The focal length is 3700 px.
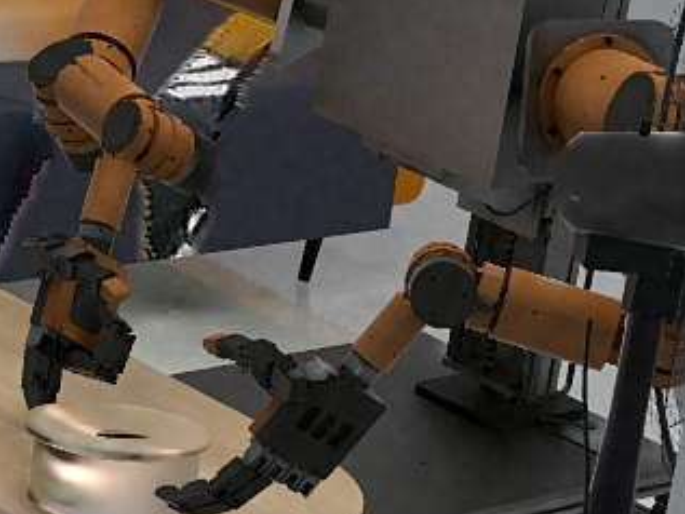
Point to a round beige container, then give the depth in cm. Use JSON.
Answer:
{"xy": [132, 504], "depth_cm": 436.0}

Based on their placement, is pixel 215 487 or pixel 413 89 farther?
pixel 413 89

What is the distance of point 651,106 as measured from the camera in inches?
171.76

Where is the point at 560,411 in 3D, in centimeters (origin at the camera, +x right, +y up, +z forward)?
(30.3, -21.5, 514.7)

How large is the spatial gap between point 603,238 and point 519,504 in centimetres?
103.0

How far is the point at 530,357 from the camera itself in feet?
16.544

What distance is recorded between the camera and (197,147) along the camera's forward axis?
469.2 cm

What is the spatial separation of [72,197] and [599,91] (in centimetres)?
187.9

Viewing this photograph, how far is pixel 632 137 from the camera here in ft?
12.646

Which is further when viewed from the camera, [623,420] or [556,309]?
[556,309]

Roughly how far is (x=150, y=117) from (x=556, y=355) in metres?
0.696

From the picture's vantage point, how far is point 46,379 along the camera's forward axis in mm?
4545

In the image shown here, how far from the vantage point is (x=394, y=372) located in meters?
5.236

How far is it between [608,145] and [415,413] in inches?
51.48

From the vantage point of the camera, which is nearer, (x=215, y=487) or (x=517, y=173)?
(x=215, y=487)

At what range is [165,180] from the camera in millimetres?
4698

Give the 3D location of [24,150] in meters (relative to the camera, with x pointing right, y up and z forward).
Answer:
(-0.528, 0.178, 6.154)

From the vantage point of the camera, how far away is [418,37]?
4803 millimetres
